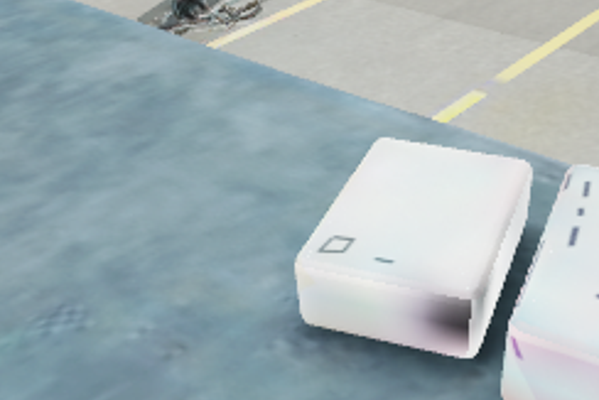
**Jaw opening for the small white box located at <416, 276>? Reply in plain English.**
Best guess: 55 millimetres.

